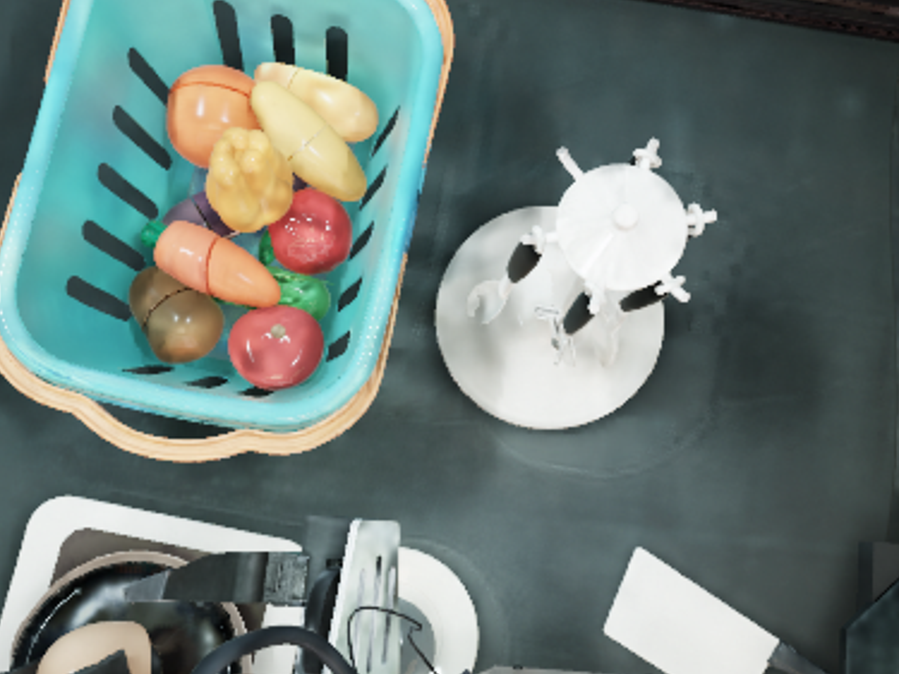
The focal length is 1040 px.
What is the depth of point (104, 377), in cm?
47.7
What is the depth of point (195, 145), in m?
0.580
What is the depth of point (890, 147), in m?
0.683
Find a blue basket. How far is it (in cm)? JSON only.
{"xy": [159, 8], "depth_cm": 55.9}
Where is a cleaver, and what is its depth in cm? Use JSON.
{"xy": [643, 617], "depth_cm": 60.6}
